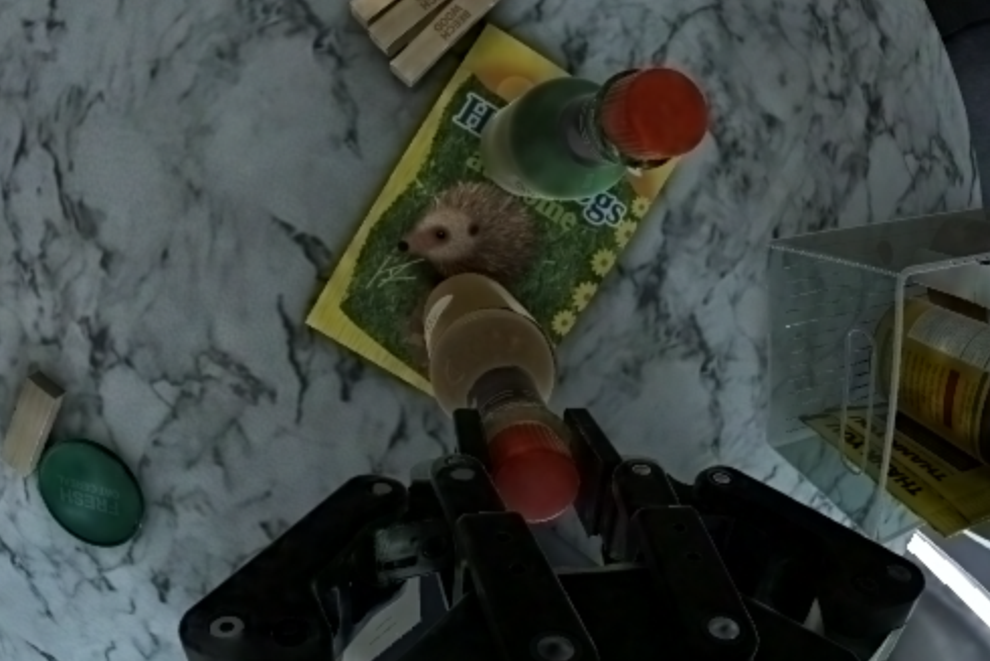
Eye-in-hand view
**Question:** How big is the gap between the gripper tips and the block at (384, 29)? Give it in centimeters. Use a full sentence.
**Answer:** Measured from the fingertips, the block at (384, 29) is 21.0 cm away.

**Question:** How far are the fingers' ends from the green oval disc at (93, 498)? Give it in centimeters. Use a full sentence.
**Answer:** From the end effector fingertips to the green oval disc at (93, 498) it is 32.0 cm.

**Question:** the depth at the green bottle at (562, 112)? Give it in centimeters. Use a full sentence.
**Answer:** The distance from the camera to the green bottle at (562, 112) is 17.6 cm.

**Question:** Checking alignment with the clear bin at (845, 290): does the arm go left or right? Use a full sentence.
**Answer:** The side of the gripper that the clear bin at (845, 290) is on is the right.

**Question:** what's the forward distance to the clear bin at (845, 290) from the fingertips along the gripper's axis
Give it in centimeters. Use a full sentence.
**Answer:** Depth-wise, along the approach, the clear bin at (845, 290) lies in front of the fingers by 8.3 cm.

**Question:** what's the in-plane offset to the green bottle at (562, 112) from the tool tip's line
Give it in centimeters. Use a full sentence.
**Answer:** Depth aside, aligning with the green bottle at (562, 112) needs a move of 1.9 cm to the right and 9.7 cm up.

**Question:** Identify whether the end effector should move up or down in the wrist image to point at the clear bin at (845, 290). Use a full sentence.
**Answer:** For the jaws to point directly at the clear bin at (845, 290), the camera frame direction is up.

